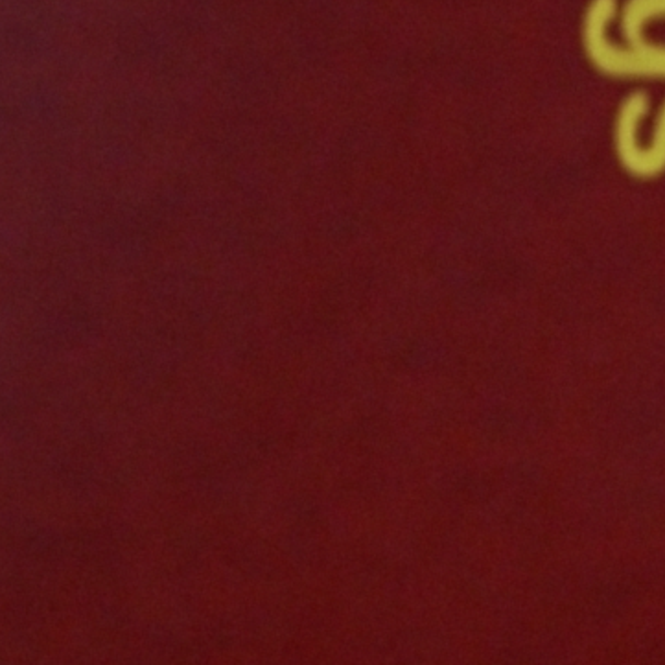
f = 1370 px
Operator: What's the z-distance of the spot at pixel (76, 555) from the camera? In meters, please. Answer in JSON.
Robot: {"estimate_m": 0.091}
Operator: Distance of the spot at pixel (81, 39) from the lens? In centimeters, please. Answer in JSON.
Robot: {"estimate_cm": 9.0}
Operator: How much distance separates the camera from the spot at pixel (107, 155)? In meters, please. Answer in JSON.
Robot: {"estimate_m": 0.090}
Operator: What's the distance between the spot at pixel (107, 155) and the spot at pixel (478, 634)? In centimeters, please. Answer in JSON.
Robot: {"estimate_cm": 4.1}
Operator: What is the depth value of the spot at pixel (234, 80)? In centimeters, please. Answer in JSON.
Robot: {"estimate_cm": 9.1}
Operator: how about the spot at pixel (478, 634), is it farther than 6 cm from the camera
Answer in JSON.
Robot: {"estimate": true}
